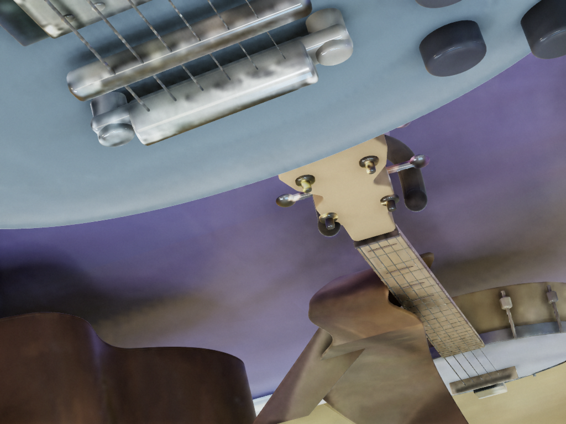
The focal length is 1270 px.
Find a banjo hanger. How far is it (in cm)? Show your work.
Pixel: (414, 198)
Edge pixels: (403, 192), (425, 187)
Size in the image = √((425 - 403)² + (192 - 187)²) = 23 px
True size ≈ 1.6 cm
Depth = focal length · true size / size in the image = 1270 · 1.6 / 23 = 88.3 cm
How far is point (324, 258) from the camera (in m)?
1.302
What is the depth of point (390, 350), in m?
1.180
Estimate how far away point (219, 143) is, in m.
0.512
